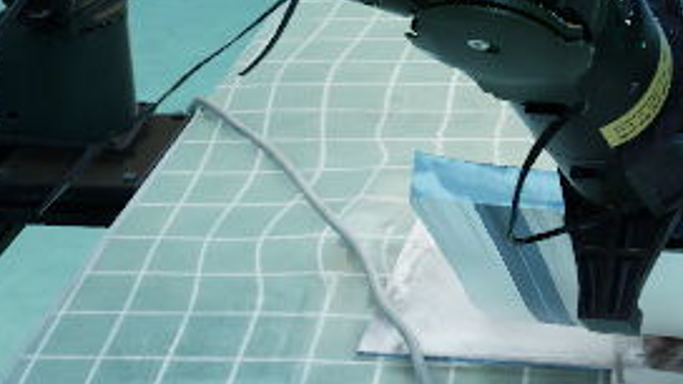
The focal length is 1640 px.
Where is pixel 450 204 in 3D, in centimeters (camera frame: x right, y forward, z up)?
(4.7, 70.9, -0.5)

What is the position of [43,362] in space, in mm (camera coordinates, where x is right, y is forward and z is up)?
(-163, 905, -94)

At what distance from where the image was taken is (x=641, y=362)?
2.767 ft

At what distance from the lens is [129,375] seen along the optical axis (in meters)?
0.89

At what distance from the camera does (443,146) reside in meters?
1.12

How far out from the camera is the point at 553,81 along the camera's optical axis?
0.50 metres

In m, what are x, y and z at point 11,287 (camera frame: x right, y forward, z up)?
(-0.509, 2.544, -0.147)

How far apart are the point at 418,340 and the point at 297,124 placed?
33.0 centimetres

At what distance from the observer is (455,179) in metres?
0.71

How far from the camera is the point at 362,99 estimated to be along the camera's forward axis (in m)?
1.20

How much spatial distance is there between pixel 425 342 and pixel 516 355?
5.1 centimetres

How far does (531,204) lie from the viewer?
27.34 inches

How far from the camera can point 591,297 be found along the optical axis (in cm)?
60.3

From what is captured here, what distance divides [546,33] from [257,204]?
601 millimetres

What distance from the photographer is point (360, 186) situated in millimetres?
1064
